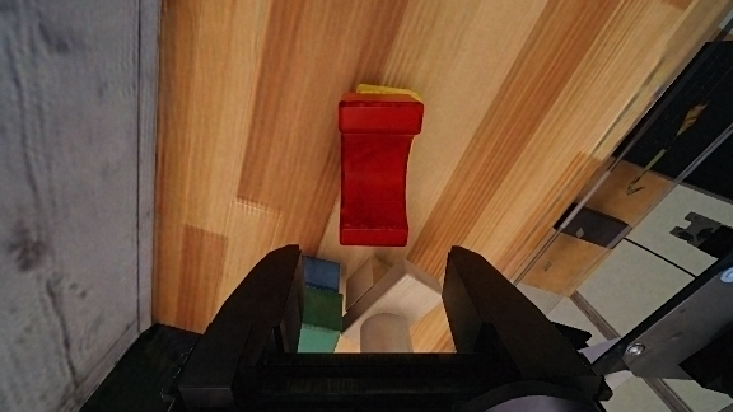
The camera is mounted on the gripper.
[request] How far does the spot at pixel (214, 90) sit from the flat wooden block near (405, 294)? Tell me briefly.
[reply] Approximately 148 mm.
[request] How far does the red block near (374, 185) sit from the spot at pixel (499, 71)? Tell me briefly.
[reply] Approximately 88 mm.
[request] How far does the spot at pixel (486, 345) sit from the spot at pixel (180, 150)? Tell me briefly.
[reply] Approximately 176 mm.
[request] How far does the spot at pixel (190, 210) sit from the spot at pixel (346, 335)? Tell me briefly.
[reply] Approximately 126 mm.
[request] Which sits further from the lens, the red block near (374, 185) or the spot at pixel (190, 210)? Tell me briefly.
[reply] the spot at pixel (190, 210)
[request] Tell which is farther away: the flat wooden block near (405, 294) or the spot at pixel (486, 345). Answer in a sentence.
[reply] The flat wooden block near (405, 294) is deeper.
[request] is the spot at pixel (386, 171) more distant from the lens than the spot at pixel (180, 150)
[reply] no
